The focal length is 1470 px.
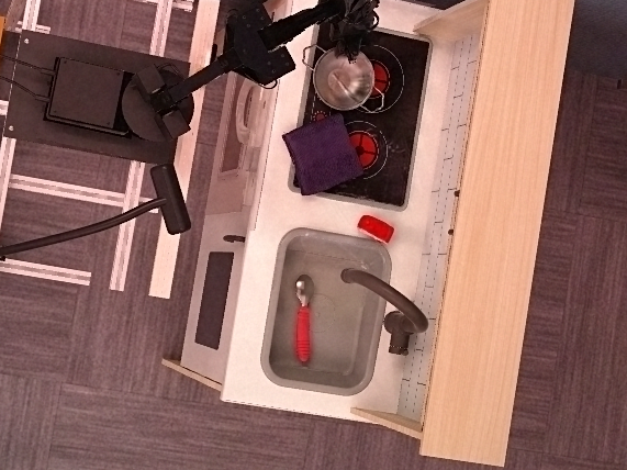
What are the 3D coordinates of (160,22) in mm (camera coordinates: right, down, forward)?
(-231, -321, 2216)

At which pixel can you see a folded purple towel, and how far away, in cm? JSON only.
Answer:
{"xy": [332, 150], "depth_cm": 225.7}

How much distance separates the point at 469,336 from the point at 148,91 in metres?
0.578

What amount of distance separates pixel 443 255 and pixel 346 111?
27.1 centimetres

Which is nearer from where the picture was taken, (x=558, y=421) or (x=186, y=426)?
(x=186, y=426)

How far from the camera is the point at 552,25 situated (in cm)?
191.1

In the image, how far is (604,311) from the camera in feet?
10.160

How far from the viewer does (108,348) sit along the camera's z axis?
2827 millimetres

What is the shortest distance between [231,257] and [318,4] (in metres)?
0.536

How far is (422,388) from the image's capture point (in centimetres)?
221.4

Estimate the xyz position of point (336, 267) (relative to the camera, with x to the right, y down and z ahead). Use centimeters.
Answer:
(3.7, 5.2, 234.8)

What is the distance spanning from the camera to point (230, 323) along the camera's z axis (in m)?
2.313

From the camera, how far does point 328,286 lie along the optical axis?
7.690 feet

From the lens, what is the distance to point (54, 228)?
9.192 ft

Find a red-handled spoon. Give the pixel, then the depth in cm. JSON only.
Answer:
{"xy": [306, 289], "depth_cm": 232.0}

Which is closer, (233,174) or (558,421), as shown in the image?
(233,174)

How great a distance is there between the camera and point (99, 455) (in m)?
2.820

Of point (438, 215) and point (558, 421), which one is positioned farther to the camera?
point (558, 421)

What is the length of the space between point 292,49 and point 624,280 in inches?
45.31

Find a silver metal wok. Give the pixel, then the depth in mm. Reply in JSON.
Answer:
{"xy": [343, 77], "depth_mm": 2281}
